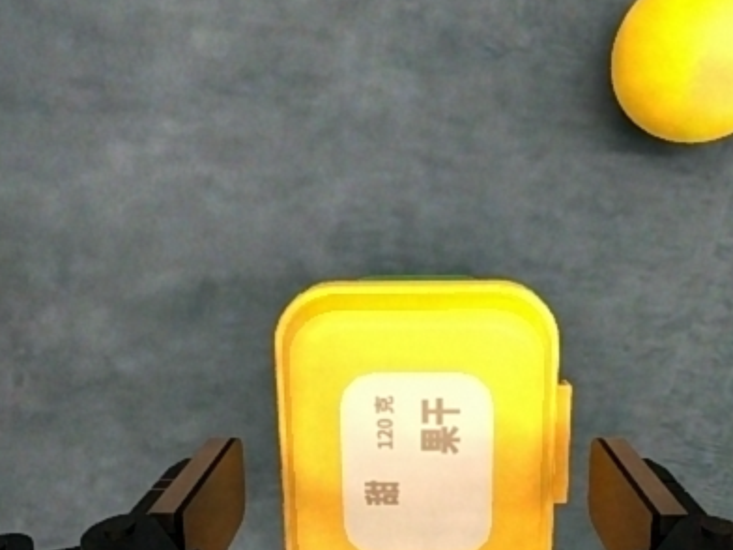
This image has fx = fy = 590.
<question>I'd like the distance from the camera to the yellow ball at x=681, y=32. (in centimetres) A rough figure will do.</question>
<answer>15 centimetres.</answer>
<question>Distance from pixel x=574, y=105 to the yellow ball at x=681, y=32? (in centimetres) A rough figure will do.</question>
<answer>5 centimetres.</answer>
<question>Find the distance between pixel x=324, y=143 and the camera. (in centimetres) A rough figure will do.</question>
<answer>21 centimetres.</answer>
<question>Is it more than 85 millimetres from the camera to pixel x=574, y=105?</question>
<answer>Yes.</answer>
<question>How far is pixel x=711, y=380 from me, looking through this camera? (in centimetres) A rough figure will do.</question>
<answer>21 centimetres.</answer>
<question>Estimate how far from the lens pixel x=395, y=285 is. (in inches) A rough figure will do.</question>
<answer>6 inches.</answer>
